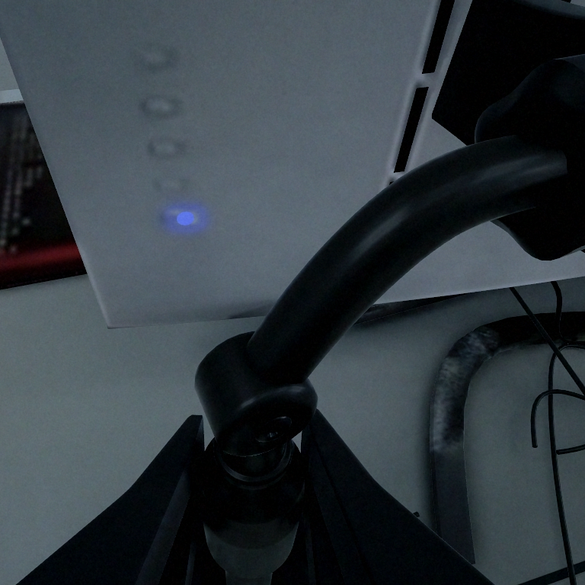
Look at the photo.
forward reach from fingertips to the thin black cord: 66 mm
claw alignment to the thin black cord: right by 148 mm and down by 124 mm
